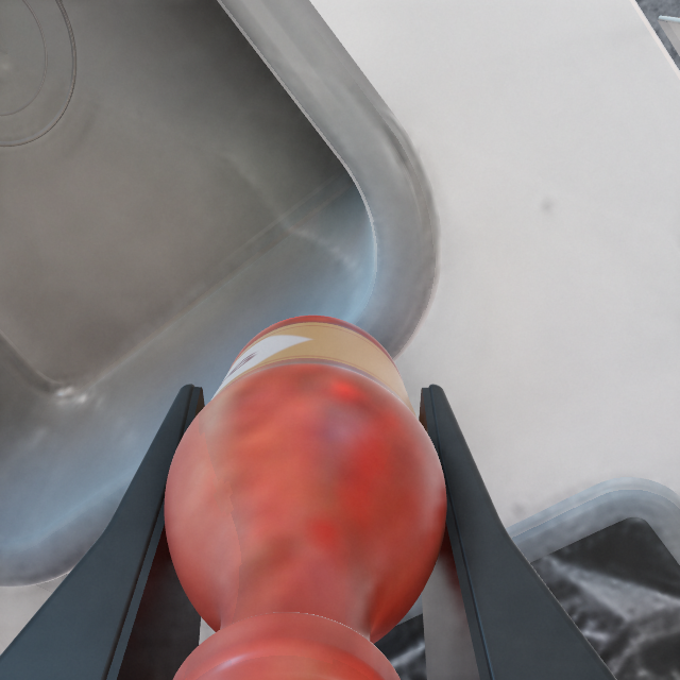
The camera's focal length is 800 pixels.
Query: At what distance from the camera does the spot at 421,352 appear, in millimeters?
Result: Approximately 169 mm
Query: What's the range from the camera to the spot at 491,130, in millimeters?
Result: Approximately 148 mm
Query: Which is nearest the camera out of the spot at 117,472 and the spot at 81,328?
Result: The spot at 117,472
